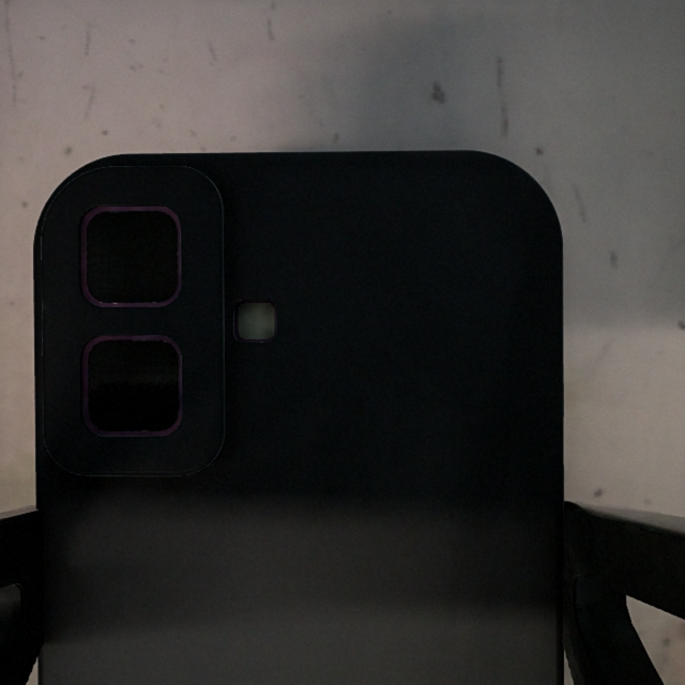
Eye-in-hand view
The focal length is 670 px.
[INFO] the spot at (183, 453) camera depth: 90 millimeters
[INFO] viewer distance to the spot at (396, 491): 92 millimeters
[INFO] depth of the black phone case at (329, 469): 92 millimeters
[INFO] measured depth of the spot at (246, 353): 92 millimeters
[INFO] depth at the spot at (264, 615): 93 millimeters
